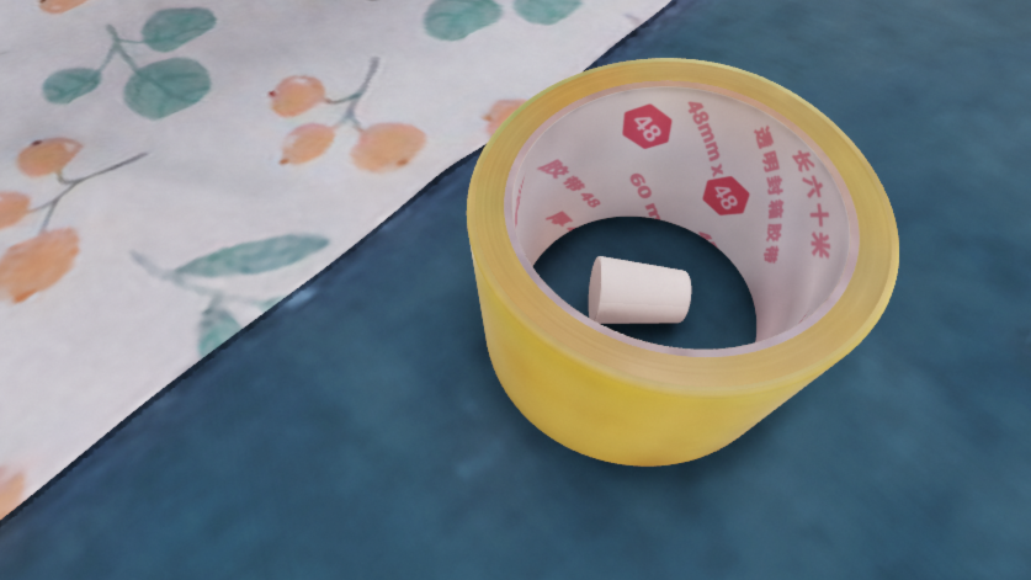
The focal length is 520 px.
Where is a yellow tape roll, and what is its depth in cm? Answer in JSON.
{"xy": [747, 161], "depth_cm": 14.6}
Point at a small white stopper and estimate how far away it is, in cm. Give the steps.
Pixel: (660, 293)
Endpoints: (588, 290), (691, 290)
Apparent size = 691 - 588 = 103 px
True size ≈ 3.1 cm
Depth = focal length * true size / apparent size = 520 * 3.1 / 103 = 15.7 cm
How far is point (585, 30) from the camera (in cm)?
22.6
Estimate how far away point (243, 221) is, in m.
0.181
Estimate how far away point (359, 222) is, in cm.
18.2
